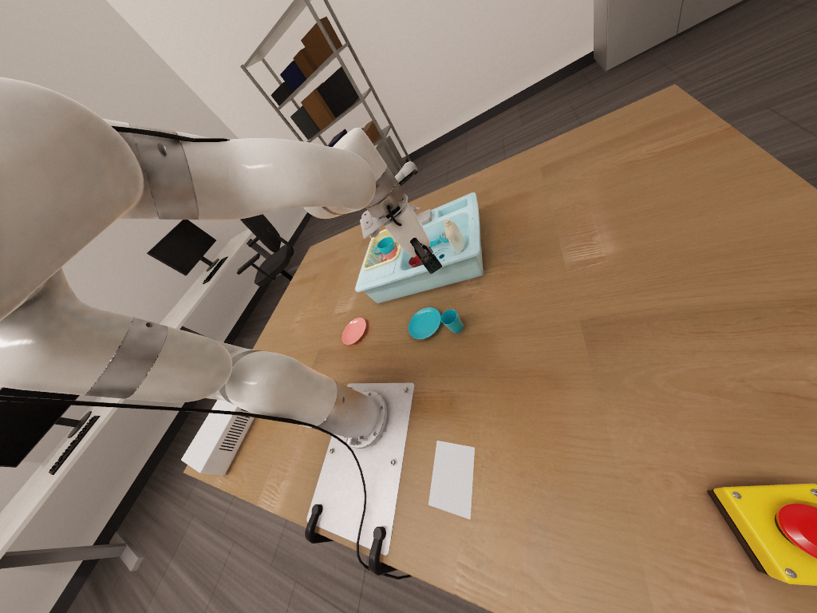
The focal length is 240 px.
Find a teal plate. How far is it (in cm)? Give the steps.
Position in the image: (419, 321)
Endpoints: (411, 336), (437, 310)
Size in pixels = √((437 − 411)² + (336 − 310)²) = 37 px
Actual size ≈ 9.8 cm
Distance from the camera = focal length × actual size / size in pixels = 240 × 9.8 / 37 = 63.6 cm
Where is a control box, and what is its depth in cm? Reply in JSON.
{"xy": [208, 448], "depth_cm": 72.9}
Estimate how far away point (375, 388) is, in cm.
63.2
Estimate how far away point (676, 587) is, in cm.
26.9
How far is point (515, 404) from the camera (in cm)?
45.0
